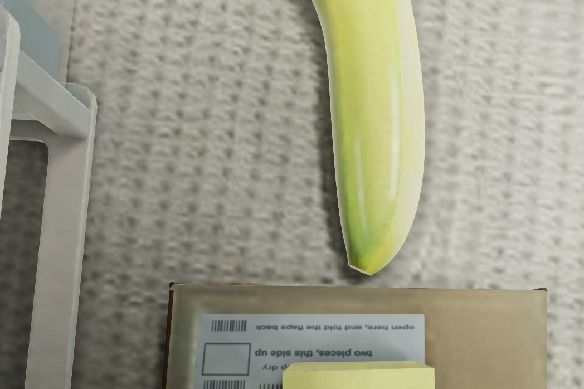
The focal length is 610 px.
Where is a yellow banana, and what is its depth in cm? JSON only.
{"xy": [379, 210], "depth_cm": 21.8}
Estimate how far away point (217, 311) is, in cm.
18.2
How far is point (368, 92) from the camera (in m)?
0.217
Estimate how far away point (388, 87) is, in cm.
21.6
